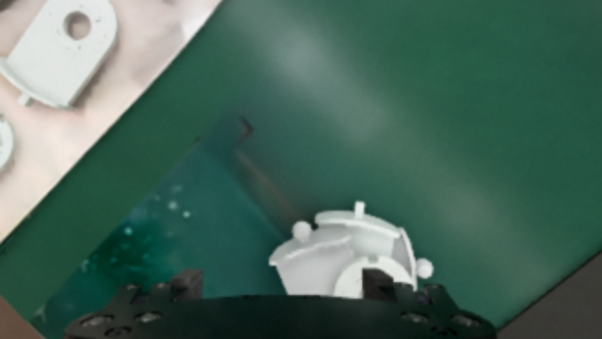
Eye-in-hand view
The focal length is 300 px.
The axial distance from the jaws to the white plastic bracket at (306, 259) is 3.0 inches.
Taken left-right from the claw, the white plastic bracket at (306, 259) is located 0.6 inches to the right.
